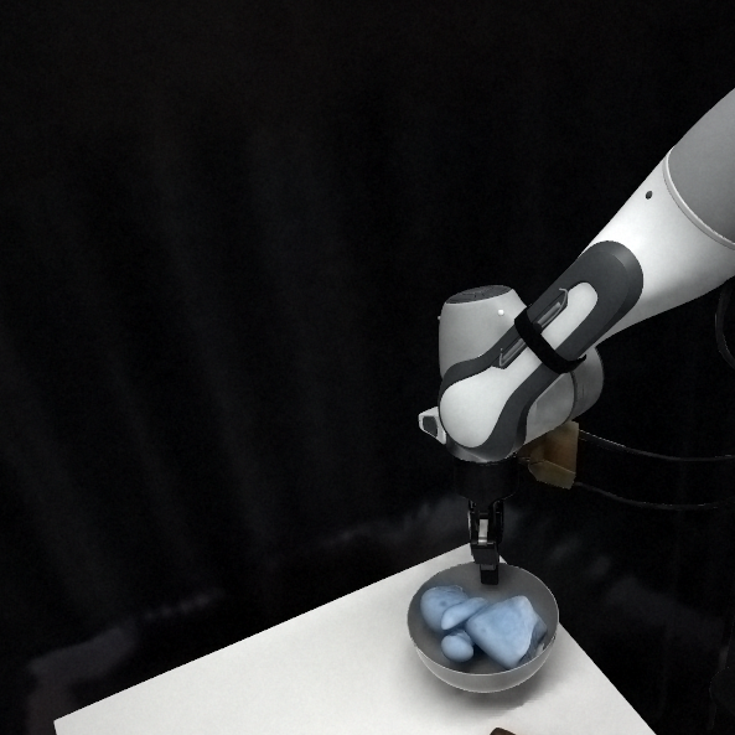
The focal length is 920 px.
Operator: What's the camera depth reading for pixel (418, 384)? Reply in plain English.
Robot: Approximately 1351 mm.
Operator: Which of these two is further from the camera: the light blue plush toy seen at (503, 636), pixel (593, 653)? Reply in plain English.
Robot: Pixel (593, 653) is further away.
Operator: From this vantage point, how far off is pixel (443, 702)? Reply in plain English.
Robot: Looks like 1023 mm.
